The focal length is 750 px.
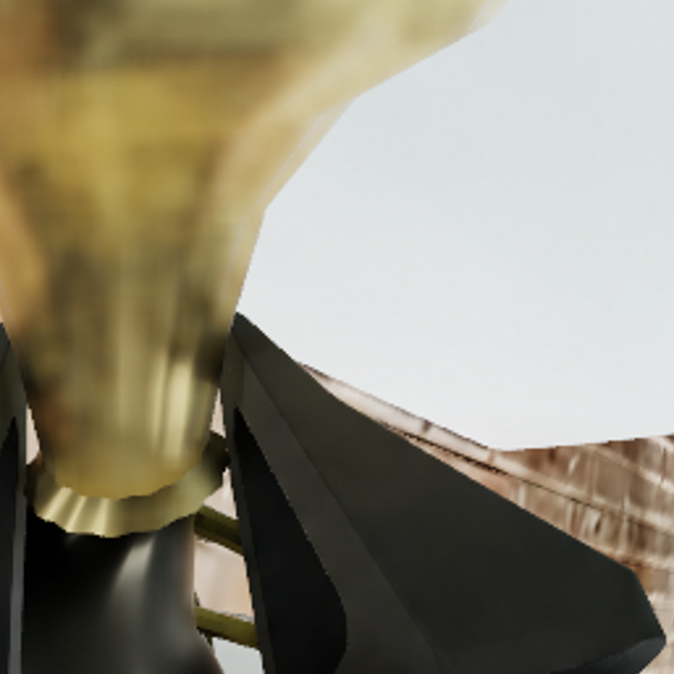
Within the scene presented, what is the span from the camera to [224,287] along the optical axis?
3.32 inches

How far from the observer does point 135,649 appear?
0.373 ft

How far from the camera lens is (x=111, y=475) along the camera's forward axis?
0.09 metres

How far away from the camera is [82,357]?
8.1 centimetres

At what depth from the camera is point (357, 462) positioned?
72 mm

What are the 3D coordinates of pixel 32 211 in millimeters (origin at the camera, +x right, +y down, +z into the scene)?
(-28, -11, 64)

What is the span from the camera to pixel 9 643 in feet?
0.28

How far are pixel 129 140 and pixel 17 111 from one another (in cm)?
1.0

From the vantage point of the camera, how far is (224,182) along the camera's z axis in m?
0.07

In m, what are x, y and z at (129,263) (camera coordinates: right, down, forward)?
(-0.021, -0.007, 0.073)

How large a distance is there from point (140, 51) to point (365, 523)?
4.2 centimetres

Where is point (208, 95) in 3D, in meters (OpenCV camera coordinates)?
(-0.009, -0.017, 0.051)

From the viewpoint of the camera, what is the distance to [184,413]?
0.09 meters

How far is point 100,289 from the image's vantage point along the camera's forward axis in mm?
74

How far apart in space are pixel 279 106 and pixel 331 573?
42mm
